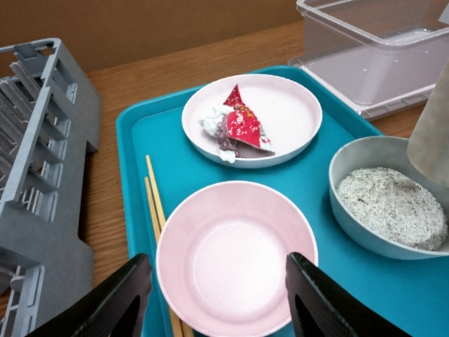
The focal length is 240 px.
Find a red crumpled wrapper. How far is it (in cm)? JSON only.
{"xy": [244, 117], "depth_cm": 28.1}
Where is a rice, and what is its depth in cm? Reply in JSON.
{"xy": [398, 195], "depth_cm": 21.3}
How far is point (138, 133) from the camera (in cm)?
35.0
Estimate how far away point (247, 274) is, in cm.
20.8
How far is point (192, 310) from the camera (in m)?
0.172
